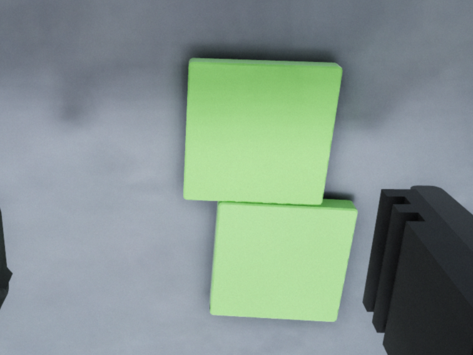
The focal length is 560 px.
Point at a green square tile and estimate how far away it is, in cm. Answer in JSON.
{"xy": [243, 135], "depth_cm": 10.0}
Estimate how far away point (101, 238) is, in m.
0.12
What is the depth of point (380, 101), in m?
0.10
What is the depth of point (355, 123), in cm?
10.2
